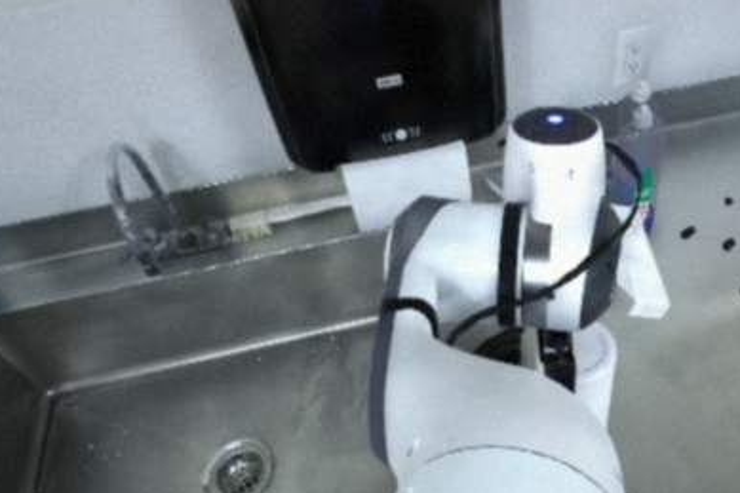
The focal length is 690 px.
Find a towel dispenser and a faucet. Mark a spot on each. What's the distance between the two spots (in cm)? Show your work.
Towel dispenser: at (406, 67), depth ≈ 93.8 cm
Faucet: at (193, 240), depth ≈ 126.3 cm
Difference in the image plane ≈ 47.8 cm
Depth difference = 126.3 − 93.8 = 32.5 cm
Total distance = √(difference in the image plane² + depth difference²) = √(47.8² + 32.5²) = 57.8 cm
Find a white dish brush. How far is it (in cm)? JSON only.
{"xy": [252, 225], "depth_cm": 127.1}
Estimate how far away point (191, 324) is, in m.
1.345
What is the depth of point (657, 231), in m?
1.225
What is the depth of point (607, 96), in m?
1.307
